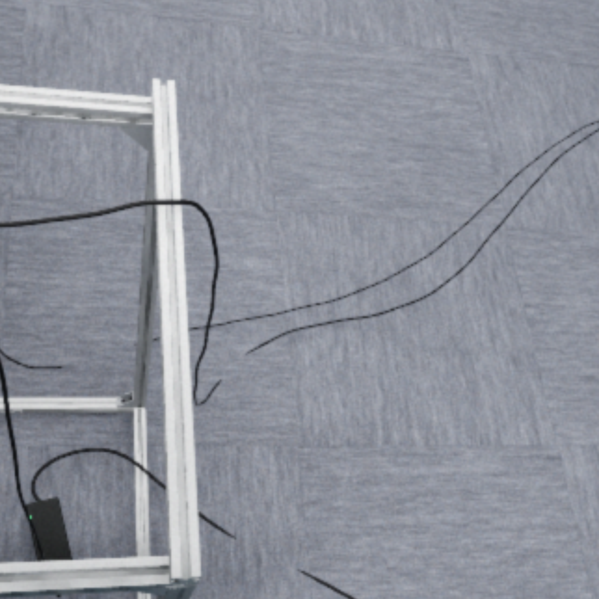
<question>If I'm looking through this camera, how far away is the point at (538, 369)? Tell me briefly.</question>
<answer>That's 1.49 meters.</answer>
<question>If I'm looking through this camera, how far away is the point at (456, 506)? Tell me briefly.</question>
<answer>That's 1.30 meters.</answer>
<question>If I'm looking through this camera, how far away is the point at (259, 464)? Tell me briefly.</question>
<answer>That's 1.26 meters.</answer>
